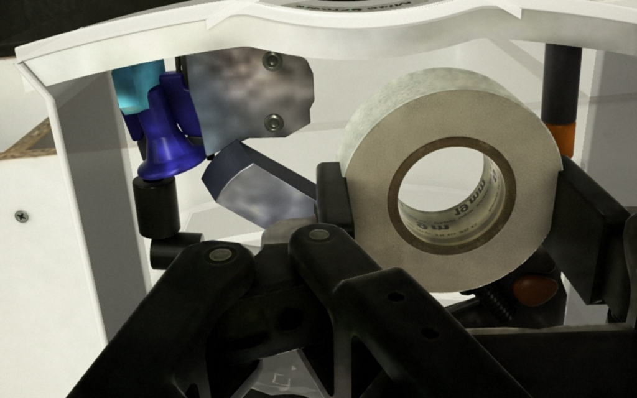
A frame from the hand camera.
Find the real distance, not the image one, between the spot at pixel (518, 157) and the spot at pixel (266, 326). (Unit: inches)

Just about 2.9 inches.

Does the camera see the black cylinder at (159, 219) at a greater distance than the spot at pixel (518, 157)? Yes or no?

Yes.

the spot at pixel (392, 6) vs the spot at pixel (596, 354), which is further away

the spot at pixel (392, 6)

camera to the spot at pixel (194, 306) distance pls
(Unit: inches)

3.9 inches from the camera.

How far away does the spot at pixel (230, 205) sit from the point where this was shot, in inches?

7.5 inches, roughly.

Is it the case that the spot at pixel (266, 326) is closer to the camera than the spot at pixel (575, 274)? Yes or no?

Yes.

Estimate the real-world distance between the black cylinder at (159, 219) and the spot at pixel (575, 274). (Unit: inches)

I'd say 4.7 inches.

